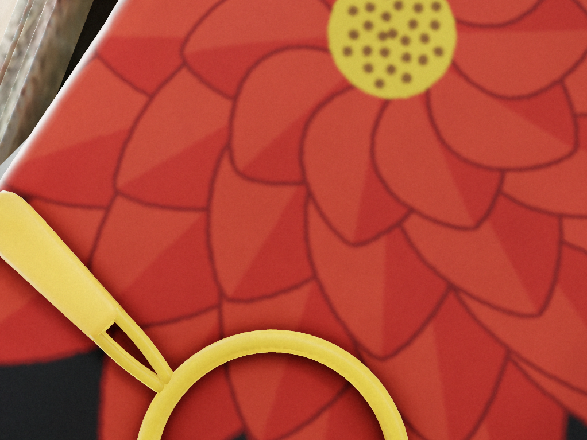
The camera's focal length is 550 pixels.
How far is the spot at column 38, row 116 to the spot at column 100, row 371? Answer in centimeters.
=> 14.1 cm.
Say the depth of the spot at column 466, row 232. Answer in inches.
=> 4.8 in.
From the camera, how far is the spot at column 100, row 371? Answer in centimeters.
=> 11.8 cm.
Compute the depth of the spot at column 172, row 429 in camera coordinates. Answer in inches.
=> 4.7 in.
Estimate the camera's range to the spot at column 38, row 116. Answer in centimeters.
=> 22.1 cm.
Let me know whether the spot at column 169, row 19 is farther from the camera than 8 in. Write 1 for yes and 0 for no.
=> 0
